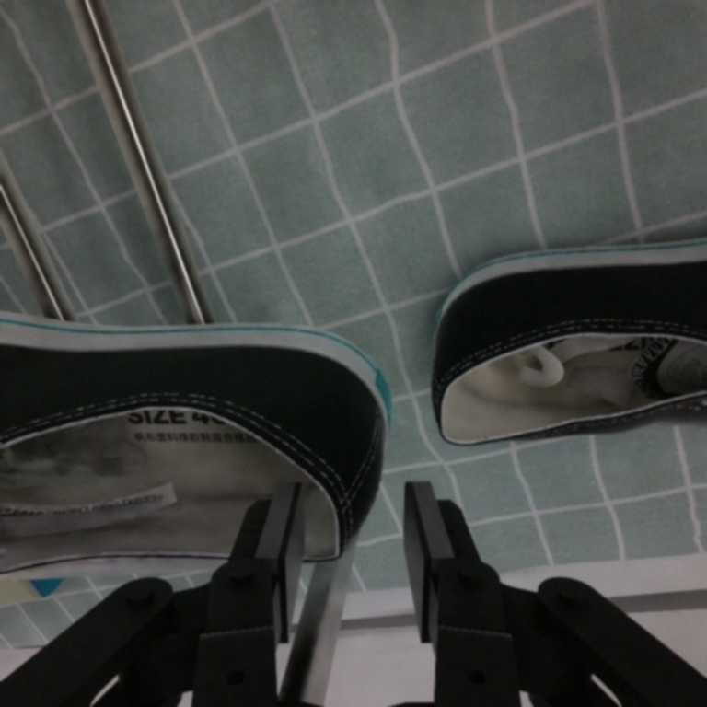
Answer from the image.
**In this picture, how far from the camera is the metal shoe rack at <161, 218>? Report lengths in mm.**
Close to 204 millimetres.

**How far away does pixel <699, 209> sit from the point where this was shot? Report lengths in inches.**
The depth is 9.4 inches.

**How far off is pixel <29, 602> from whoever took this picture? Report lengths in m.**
It's 0.434 metres away.

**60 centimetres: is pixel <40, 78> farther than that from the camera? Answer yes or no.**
no

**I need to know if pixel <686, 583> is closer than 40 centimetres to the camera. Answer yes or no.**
yes

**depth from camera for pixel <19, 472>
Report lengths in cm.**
Somewhere near 21.8 centimetres.

